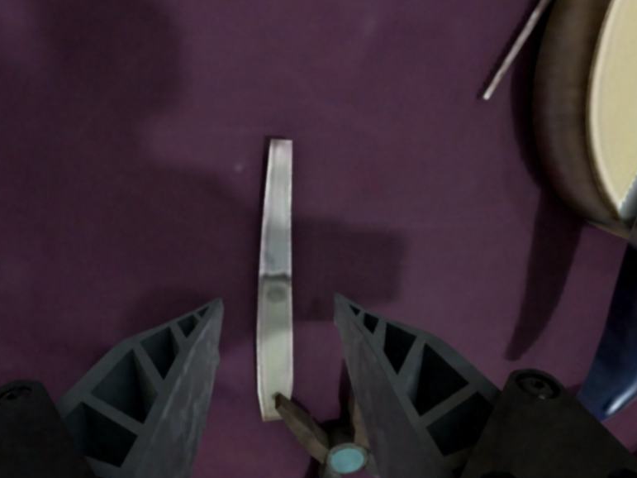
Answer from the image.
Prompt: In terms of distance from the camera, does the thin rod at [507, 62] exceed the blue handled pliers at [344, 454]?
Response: No.

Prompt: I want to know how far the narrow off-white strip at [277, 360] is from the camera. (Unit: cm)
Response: 13.8 cm.

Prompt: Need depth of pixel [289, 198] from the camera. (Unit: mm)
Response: 119 mm.

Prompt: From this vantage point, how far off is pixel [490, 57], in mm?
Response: 120 mm.

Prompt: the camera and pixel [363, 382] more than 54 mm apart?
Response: Yes.

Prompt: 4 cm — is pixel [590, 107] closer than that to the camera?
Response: No.

